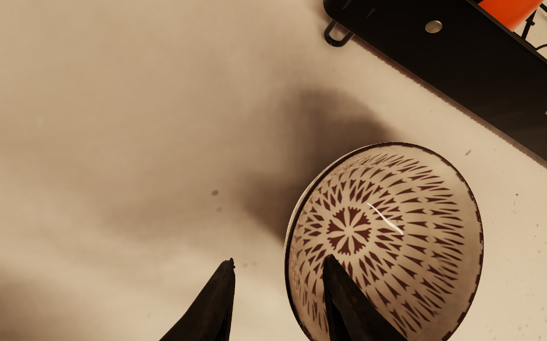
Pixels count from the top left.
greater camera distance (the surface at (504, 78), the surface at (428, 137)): The surface at (428, 137).
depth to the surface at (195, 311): 7 centimetres.
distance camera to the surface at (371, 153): 11 centimetres.
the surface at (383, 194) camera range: 15 centimetres.
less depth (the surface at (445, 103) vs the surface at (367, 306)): The surface at (367, 306).
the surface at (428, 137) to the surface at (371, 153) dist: 11 centimetres.
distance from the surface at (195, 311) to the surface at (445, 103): 23 centimetres.
